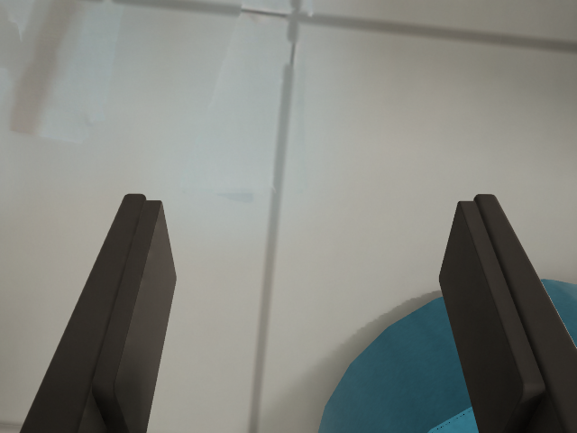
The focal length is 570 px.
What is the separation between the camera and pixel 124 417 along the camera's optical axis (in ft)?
0.275

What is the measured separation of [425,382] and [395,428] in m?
0.057

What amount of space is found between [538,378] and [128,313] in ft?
0.197

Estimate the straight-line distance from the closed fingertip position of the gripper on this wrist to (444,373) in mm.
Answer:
518

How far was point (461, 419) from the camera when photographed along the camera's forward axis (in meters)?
0.521

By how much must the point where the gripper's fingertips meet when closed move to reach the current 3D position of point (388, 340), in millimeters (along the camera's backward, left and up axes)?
(-599, -120, -150)

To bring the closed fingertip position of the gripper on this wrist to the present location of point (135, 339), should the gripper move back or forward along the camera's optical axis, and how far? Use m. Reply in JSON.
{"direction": "back", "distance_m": 0.026}

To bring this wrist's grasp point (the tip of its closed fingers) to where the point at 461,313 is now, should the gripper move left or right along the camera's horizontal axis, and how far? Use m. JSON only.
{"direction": "right", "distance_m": 0.028}

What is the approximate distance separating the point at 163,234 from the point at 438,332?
59.8 cm

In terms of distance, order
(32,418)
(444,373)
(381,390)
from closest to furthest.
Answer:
(32,418)
(444,373)
(381,390)

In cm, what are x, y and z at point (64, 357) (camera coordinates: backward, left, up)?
(-8.1, 3.2, -2.0)

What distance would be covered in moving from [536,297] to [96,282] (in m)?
0.069

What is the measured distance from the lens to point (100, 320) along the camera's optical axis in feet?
0.281

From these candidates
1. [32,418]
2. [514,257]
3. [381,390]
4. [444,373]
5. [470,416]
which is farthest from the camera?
[381,390]

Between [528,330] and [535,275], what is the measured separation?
1.2cm

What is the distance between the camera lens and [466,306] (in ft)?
0.339

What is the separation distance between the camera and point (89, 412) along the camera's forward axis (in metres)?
0.078

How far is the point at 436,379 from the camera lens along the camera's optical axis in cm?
58.4

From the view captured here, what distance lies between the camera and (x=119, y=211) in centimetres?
10.5

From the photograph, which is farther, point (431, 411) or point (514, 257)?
point (431, 411)

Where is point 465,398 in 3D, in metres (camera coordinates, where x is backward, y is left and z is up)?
(-0.533, -0.165, -0.169)

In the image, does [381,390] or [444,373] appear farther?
[381,390]

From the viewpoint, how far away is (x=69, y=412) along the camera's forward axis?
75mm

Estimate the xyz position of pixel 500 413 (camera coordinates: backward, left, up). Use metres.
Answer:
(-0.087, -0.032, -0.030)

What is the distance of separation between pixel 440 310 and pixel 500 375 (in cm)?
63.9

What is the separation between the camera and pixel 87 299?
8.9 cm

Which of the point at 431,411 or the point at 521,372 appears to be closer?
the point at 521,372
